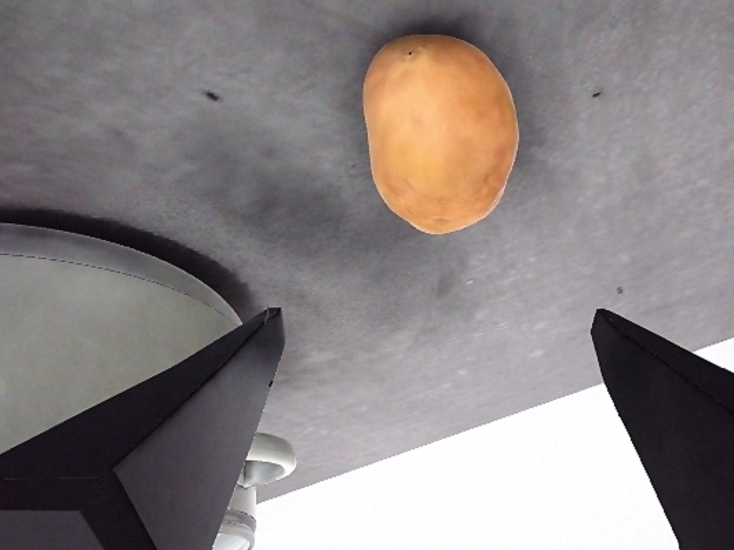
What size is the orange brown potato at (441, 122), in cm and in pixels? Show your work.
Physical size ≈ 8.1 cm
Opposite edges: (430, 34), (455, 230)
Size in the image = √((455 - 430)² + (230 - 34)²) = 198 px
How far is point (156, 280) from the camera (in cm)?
24.9
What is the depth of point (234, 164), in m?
0.249
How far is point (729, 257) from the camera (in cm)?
46.4
